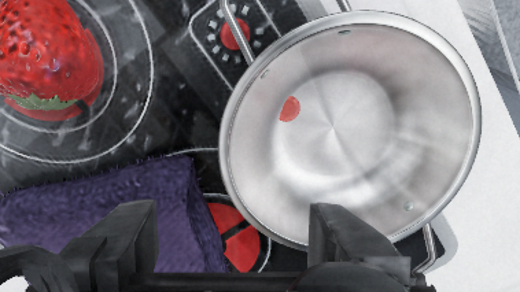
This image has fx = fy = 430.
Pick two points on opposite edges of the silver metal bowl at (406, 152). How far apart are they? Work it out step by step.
Physical size ≈ 9.3 cm
Edges: (236, 84), (481, 129)
Size in the image = √((481 - 236)² + (129 - 84)²) = 249 px
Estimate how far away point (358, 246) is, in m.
0.109
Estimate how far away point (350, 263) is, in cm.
9.4
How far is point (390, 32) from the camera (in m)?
0.146
